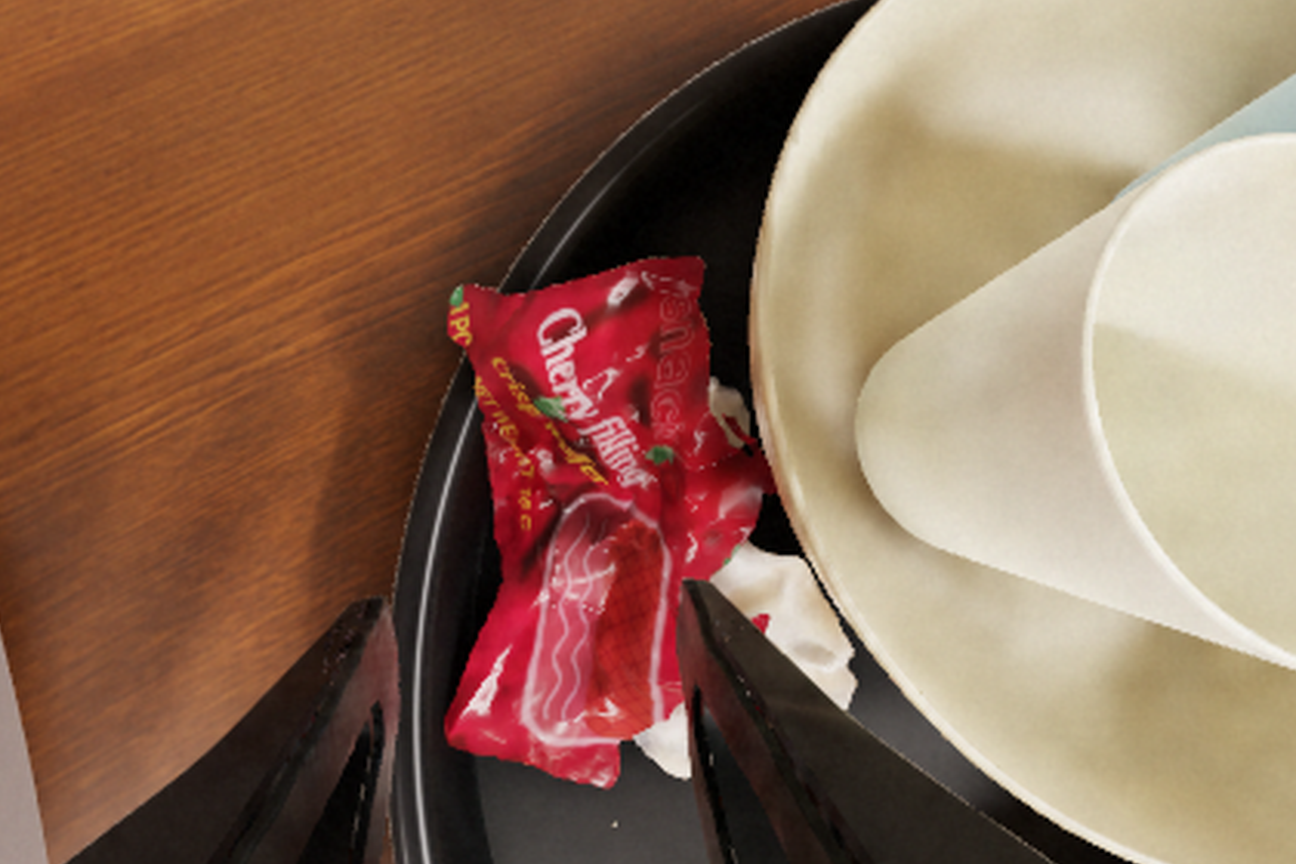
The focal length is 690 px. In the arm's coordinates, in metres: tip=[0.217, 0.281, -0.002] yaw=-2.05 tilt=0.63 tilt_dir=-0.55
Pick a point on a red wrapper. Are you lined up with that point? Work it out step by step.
Red wrapper: at (578, 581)
Going straight down, the gripper lands at: (525, 574)
Gap right in the image ≈ 0.012 m
Gap up in the image ≈ -0.002 m
Image right, in the arm's axes = (cos(yaw), sin(yaw)) = (cos(-2.05), sin(-2.05)) = (-0.461, -0.887)
Image up, in the arm's axes = (-sin(yaw), cos(yaw)) = (0.887, -0.461)
Move = gap right × image right + gap up × image up = 0.012 × (-0.461, -0.887) + (-0.002) × (0.887, -0.461) = (-0.007, -0.010) m
Target = tip + move = (0.217, 0.281) + (-0.007, -0.010) = (0.210, 0.271) m
Length of the move = √((-0.007)² + (-0.010)²) = 0.012 m
Lined up (within 0.02 m)? 0.012 < 0.02, so yes
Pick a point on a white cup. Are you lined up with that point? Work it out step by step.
White cup: at (1242, 424)
Going straight down, the gripper lands at: (525, 574)
Gap right in the image ≈ 0.143 m
Gap up in the image ≈ 0.026 m
Image right, in the arm's axes = (cos(yaw), sin(yaw)) = (cos(-2.05), sin(-2.05)) = (-0.461, -0.887)
Image up, in the arm's axes = (-sin(yaw), cos(yaw)) = (0.887, -0.461)
Move = gap right × image right + gap up × image up = 0.143 × (-0.461, -0.887) + 0.026 × (0.887, -0.461) = (-0.043, -0.139) m
Target = tip + move = (0.217, 0.281) + (-0.043, -0.139) = (0.174, 0.142) m
Length of the move = √((-0.043)² + (-0.139)²) = 0.145 m
Lined up (within 0.02 m)? 0.145 ≥ 0.02, so no
